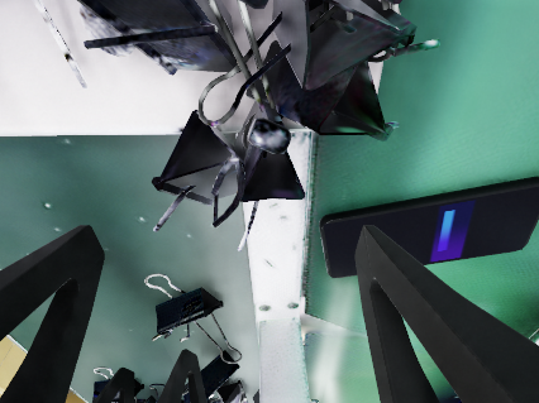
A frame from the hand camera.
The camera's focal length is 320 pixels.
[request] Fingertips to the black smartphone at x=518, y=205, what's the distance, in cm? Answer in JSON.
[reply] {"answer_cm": 21.0}
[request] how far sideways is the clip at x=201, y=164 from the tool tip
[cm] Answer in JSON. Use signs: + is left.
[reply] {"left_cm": 1.6}
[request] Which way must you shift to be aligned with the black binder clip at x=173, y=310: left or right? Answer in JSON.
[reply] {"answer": "left"}
